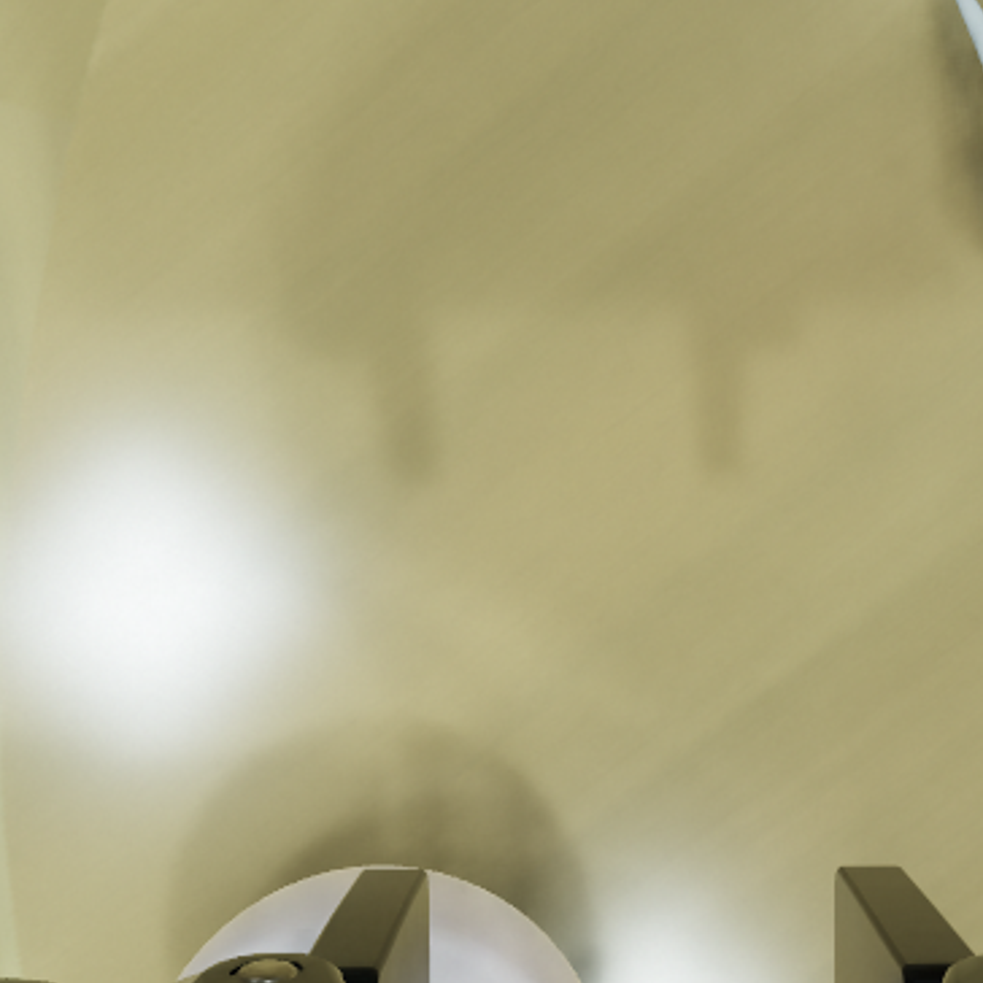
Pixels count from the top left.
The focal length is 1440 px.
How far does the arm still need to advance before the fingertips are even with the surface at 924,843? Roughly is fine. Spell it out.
Ten centimetres.
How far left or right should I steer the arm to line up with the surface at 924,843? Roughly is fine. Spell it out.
Five centimetres right.
